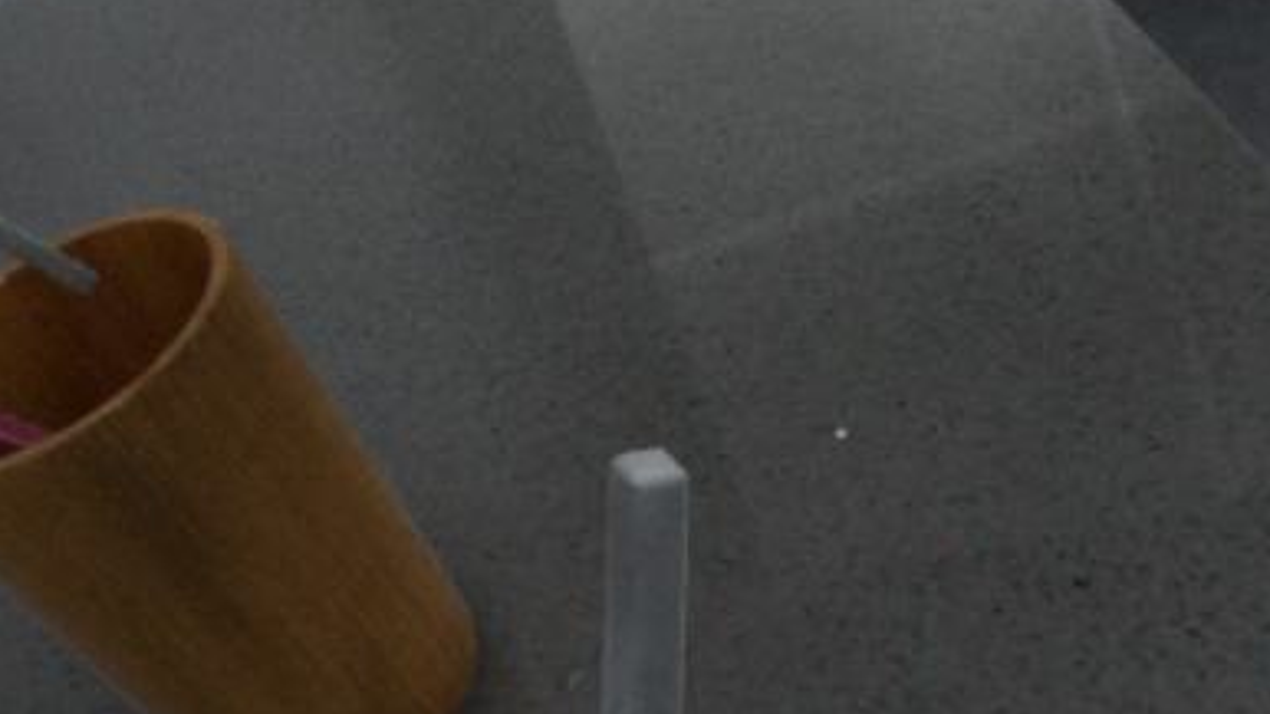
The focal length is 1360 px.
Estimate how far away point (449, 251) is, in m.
0.499
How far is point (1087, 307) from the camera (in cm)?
36.8
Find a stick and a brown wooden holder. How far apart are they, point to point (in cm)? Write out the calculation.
Stick: at (653, 639), depth ≈ 9.3 cm
Brown wooden holder: at (314, 649), depth ≈ 30.2 cm
Difference in the image plane ≈ 7.4 cm
Depth difference = 30.2 - 9.3 = 20.9 cm
Distance = √(difference in the image plane² + depth difference²) = √(7.4² + 20.9²) = 22.2 cm
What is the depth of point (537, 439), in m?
0.409
